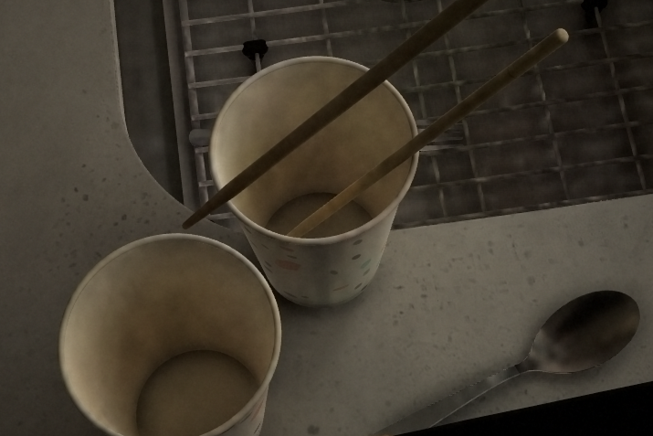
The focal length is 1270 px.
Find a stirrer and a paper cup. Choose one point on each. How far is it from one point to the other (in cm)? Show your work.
Stirrer: at (447, 23), depth ≈ 30.4 cm
Paper cup: at (156, 379), depth ≈ 59.7 cm
Difference across the image ≈ 16.2 cm
Depth difference = 59.7 - 30.4 = 29.3 cm
Distance = √(difference across the image² + depth difference²) = √(16.2² + 29.3²) = 33.5 cm
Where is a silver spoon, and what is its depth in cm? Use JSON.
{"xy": [594, 322], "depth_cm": 60.2}
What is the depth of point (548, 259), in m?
0.623
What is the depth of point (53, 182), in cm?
65.0
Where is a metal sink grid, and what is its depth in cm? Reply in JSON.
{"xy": [590, 1], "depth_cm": 93.7}
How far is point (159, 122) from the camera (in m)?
0.863
